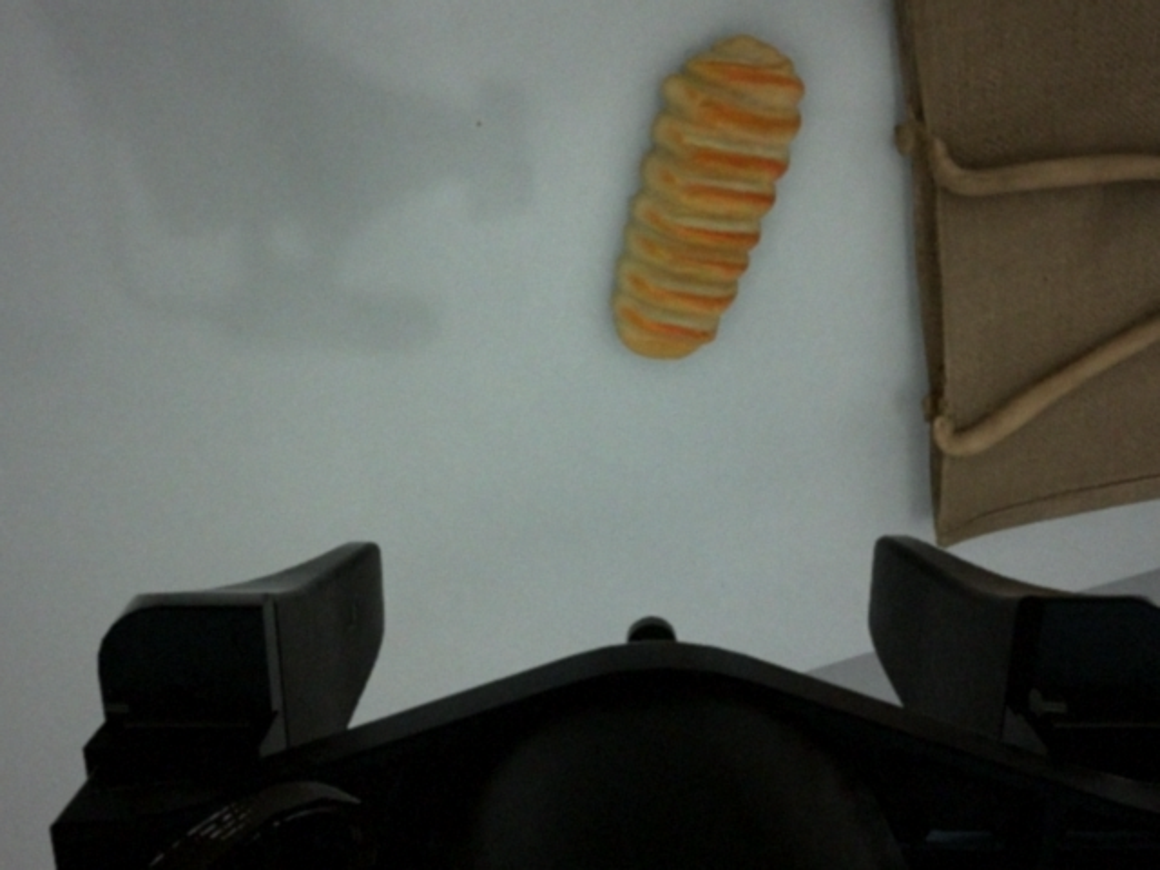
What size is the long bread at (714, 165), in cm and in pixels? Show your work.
Physical size ≈ 15.9 cm
Edge pixels: (662, 358), (750, 36)
Apparent size = √((750 − 662)² + (358 − 36)²) = 334 px
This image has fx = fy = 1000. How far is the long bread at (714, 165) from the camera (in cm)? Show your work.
Distance from the camera = focal length × physical size ÷ apparent size = 1000 × 15.9 ÷ 334 = 47.6 cm
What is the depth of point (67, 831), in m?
0.12
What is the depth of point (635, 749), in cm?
10.2
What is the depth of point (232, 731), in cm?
13.4
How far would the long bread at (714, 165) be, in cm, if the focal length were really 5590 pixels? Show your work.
Distance from the camera = focal length × physical size ÷ apparent size = 5590 × 15.9 ÷ 334 = 266.1 cm
